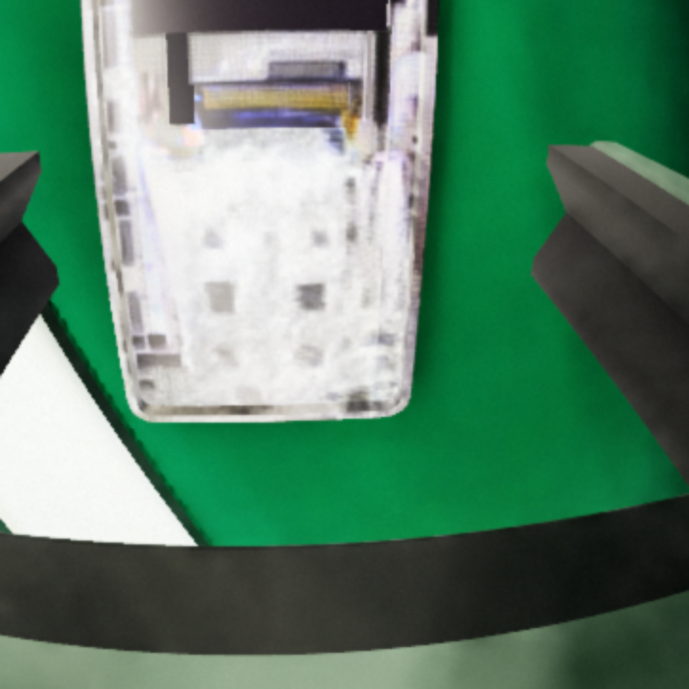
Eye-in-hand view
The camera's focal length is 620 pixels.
The estimated depth of the spot at 393,556 from the camera is 2.4 centimeters.
Checking the spot at 425,486 against the partly assembled phone at 265,84, the one with less depth is the partly assembled phone at 265,84.
The spot at 353,160 appears at a camera distance of 10.3 centimeters.
In this image, the depth of the spot at 309,387 is roughly 12.7 centimeters.
